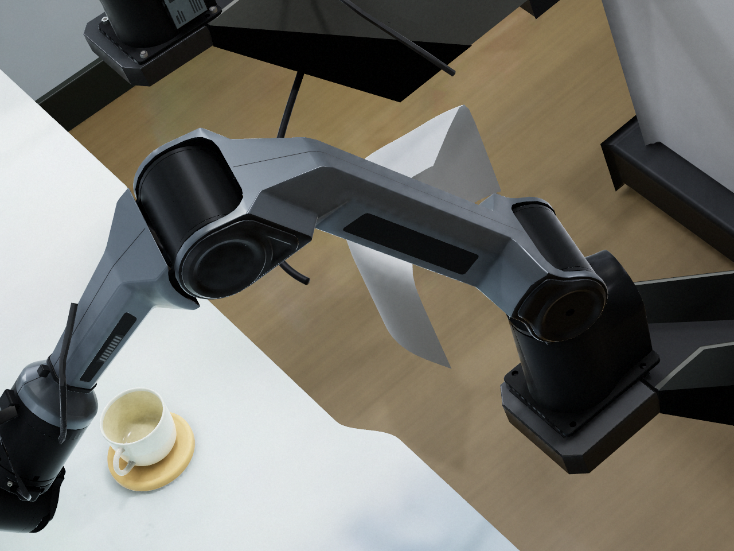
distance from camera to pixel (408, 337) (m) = 2.44
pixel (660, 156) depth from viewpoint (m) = 2.72
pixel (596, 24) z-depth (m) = 3.02
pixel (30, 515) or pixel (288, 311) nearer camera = pixel (30, 515)
